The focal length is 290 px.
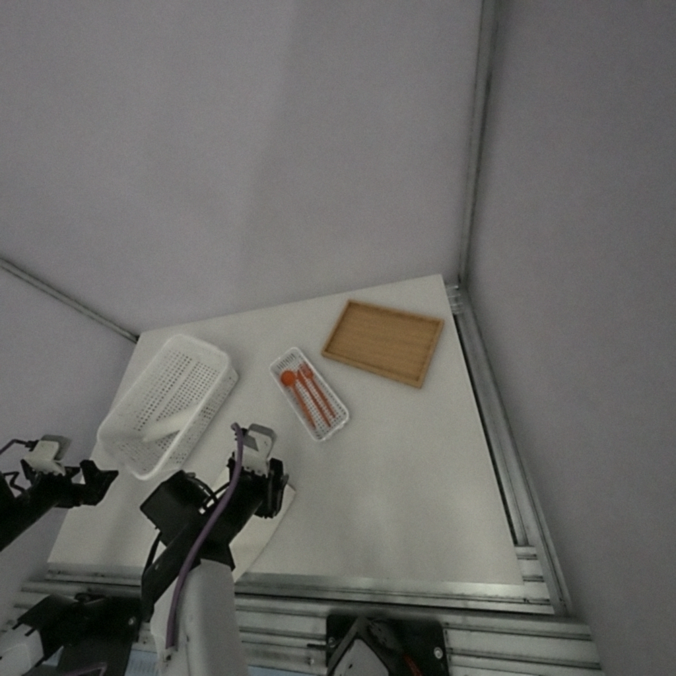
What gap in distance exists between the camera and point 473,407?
63.7 cm

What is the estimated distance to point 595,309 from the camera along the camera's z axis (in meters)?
0.311

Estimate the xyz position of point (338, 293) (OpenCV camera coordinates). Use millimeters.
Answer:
(3, -142, 915)

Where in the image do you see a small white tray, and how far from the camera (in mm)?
(298, 352), 825 mm

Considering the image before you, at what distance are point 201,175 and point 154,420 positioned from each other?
69.8 centimetres

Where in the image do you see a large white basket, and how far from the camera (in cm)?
[111,432], 78.7 cm

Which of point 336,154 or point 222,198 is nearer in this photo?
point 336,154

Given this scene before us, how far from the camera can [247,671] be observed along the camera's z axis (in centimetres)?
23.8

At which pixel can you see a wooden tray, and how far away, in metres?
(395, 377), 0.697 metres

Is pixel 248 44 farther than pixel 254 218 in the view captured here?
No

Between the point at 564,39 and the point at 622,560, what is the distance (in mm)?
571

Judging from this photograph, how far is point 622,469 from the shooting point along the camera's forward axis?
30.8cm

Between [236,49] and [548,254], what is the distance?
1.781ft

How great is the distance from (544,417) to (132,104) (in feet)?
2.864

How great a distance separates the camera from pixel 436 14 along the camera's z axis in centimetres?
40.2

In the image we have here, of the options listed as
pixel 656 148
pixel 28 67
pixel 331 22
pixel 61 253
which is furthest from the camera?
pixel 61 253

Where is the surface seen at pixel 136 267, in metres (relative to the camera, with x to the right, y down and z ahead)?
(-0.570, -0.199, 0.813)

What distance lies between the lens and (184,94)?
476 mm

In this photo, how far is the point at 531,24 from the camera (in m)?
0.346

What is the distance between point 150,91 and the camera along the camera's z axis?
0.473m
